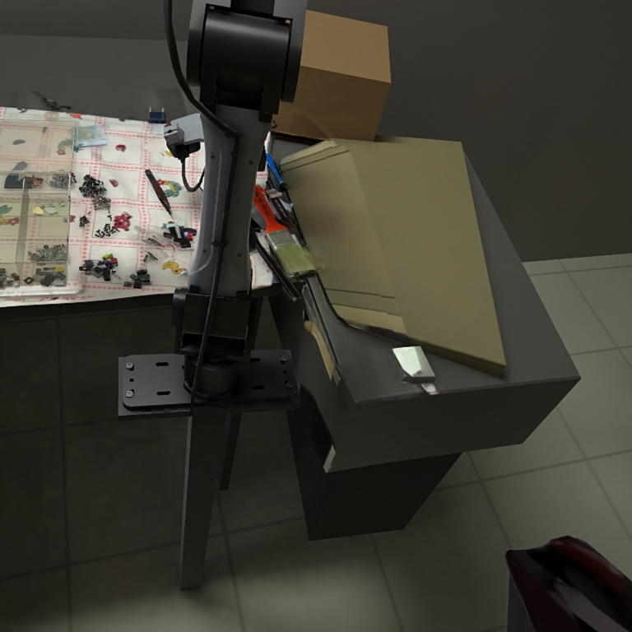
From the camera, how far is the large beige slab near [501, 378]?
By my estimate, the large beige slab near [501, 378] is 850 millimeters from the camera.
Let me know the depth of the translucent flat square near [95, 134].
The estimated depth of the translucent flat square near [95, 134] from the camera is 1000 millimeters.
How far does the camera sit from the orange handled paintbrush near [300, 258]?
The distance from the camera to the orange handled paintbrush near [300, 258] is 906 millimeters.
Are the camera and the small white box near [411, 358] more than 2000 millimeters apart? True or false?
False.
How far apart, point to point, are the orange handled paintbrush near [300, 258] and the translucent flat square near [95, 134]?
The Euclidean distance from the orange handled paintbrush near [300, 258] to the translucent flat square near [95, 134] measures 395 millimeters.
